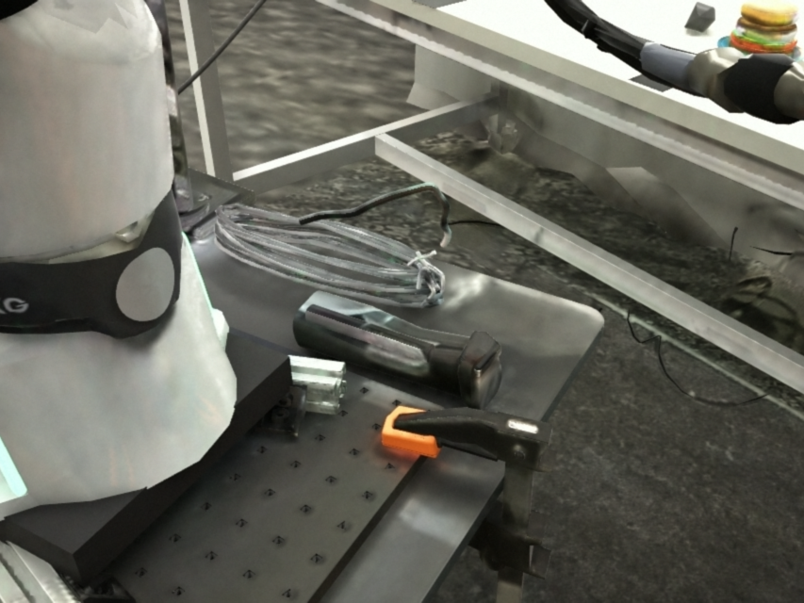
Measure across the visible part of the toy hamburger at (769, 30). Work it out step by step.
Actual size ≈ 6.8 cm
Edges: (735, 27), (796, 34)
Size in pixels = sqrt((796 - 735)^2 + (34 - 27)^2) = 61 px
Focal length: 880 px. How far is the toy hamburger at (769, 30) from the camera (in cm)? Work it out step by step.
Distance from the camera = focal length * actual size / size in pixels = 880 * 6.8 / 61 = 98.1 cm
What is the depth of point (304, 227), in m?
0.737
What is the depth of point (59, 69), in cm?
33.6
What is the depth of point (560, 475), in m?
1.550
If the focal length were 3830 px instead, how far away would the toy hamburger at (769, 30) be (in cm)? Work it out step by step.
Distance from the camera = focal length * actual size / size in pixels = 3830 * 6.8 / 61 = 427.0 cm
